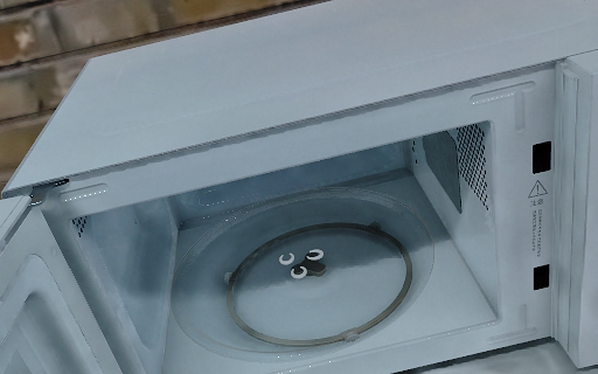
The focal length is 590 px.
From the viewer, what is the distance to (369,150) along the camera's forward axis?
2.248ft

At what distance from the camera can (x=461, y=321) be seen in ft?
1.549

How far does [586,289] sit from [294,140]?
9.06 inches

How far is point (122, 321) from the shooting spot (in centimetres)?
43.0

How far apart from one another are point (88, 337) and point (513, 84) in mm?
316

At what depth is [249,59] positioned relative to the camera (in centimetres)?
47.8

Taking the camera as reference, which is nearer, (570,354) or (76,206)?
(76,206)

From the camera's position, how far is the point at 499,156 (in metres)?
0.388

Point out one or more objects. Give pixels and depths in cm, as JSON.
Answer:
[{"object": "turntable plate", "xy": [361, 260], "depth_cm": 55.4}]

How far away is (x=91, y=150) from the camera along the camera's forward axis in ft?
1.256

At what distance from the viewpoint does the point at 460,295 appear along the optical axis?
0.498m

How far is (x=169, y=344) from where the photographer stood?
520mm

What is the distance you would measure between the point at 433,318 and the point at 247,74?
24.7 cm

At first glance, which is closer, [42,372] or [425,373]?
[42,372]

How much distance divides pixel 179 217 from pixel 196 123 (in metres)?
0.314

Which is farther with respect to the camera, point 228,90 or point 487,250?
point 487,250

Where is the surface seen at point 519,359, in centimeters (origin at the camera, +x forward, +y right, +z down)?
(49.1, 18.4, 14.4)

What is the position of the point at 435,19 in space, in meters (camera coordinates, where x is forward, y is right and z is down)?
(0.465, 0.108, -0.132)
